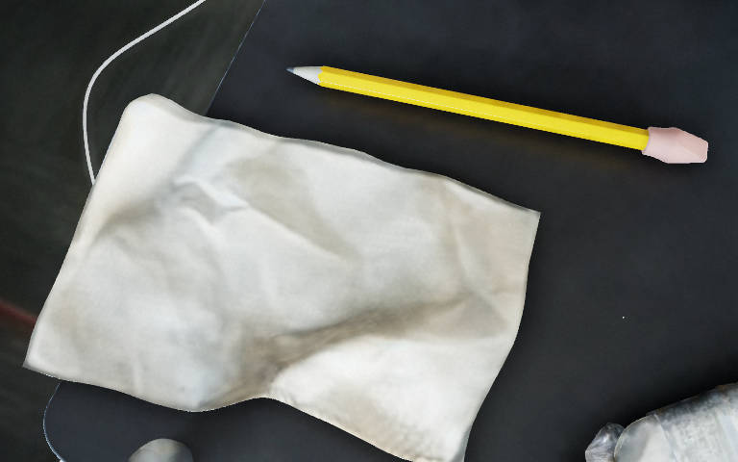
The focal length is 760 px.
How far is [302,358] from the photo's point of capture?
256 mm

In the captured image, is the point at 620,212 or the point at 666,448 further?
the point at 620,212

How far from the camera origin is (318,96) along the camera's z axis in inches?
12.06

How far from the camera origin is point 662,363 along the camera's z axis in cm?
27.7

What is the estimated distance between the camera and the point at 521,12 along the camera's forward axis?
0.317 metres

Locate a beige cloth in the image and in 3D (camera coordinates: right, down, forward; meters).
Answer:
(317, 234), at (-0.019, 0.001, 0.283)

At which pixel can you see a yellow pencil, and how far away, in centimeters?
[663, 142], 28.7 centimeters

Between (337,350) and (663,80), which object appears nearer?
(337,350)

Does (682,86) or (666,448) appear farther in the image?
(682,86)

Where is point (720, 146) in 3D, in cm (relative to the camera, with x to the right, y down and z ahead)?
(13.8, -3.3, 30.0)

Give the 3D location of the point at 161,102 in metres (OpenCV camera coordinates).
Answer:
(-0.080, -0.049, 0.294)

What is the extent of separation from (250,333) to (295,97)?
3.78 inches

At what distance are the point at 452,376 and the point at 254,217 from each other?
0.093m

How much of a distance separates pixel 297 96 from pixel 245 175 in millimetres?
41

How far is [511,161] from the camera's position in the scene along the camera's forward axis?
0.298 m

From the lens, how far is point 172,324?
0.905ft

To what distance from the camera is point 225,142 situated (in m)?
0.293

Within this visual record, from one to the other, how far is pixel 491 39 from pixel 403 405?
0.502ft

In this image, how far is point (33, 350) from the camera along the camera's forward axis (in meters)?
0.270
